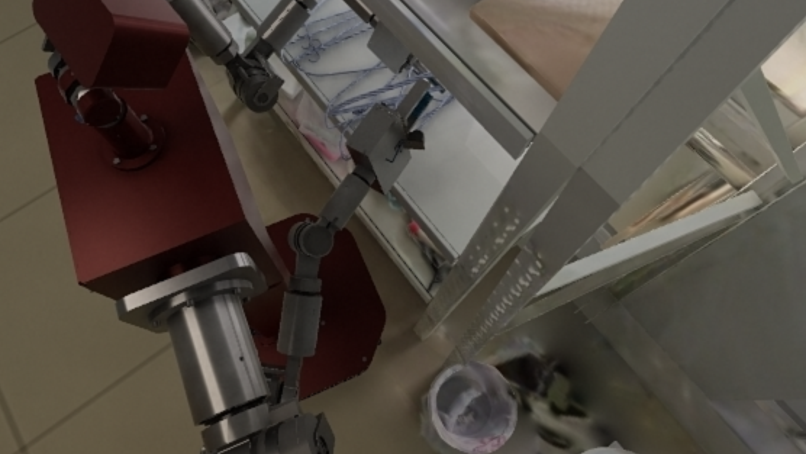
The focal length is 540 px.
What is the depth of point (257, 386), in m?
0.55
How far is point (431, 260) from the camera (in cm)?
140.1
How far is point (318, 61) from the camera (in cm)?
116.4
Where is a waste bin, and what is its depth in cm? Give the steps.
Position in the image: (460, 419)
Opposite edges: (442, 438), (502, 377)
Span in pixels = √((502 − 442)² + (438 − 377)²) = 86 px
True span ≈ 23.7 cm
Distance from the camera = focal length × true span / span in pixels = 540 × 23.7 / 86 = 148.8 cm
